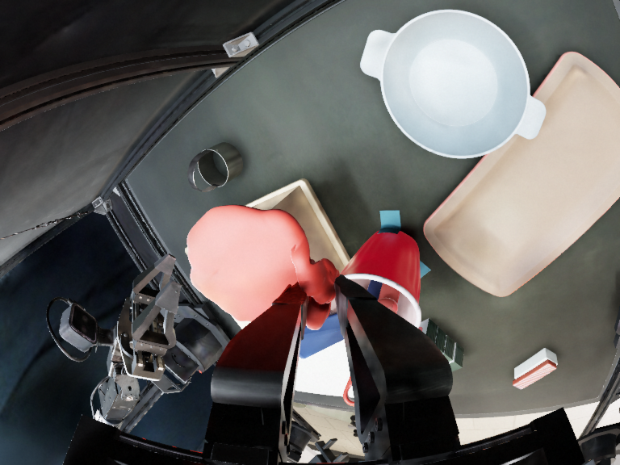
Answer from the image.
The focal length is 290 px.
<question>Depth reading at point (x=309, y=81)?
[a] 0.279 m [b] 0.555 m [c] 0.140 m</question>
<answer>[a]</answer>
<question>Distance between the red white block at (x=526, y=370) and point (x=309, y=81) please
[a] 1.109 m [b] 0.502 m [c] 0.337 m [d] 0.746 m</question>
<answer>[b]</answer>
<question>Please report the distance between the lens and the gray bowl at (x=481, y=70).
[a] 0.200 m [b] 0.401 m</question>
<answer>[a]</answer>
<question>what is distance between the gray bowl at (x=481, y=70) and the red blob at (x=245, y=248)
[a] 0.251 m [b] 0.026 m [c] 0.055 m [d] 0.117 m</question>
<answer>[a]</answer>
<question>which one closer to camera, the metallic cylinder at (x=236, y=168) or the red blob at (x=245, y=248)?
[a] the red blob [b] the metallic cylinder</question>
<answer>[a]</answer>
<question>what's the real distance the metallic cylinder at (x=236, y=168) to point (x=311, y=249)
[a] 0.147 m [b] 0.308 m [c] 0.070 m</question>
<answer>[a]</answer>
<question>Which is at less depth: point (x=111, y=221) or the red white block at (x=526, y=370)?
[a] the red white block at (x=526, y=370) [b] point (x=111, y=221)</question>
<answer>[a]</answer>
